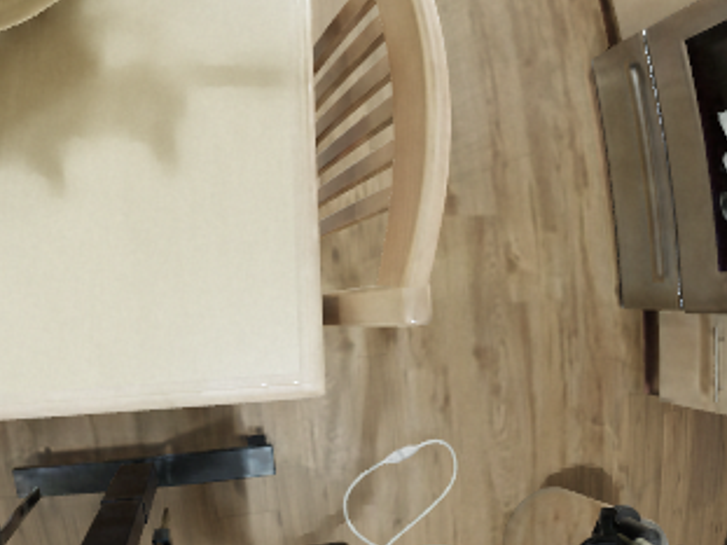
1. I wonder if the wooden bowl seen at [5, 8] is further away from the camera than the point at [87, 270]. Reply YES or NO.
NO
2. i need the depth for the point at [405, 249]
47.0 cm
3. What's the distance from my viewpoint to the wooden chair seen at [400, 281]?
46.4 cm
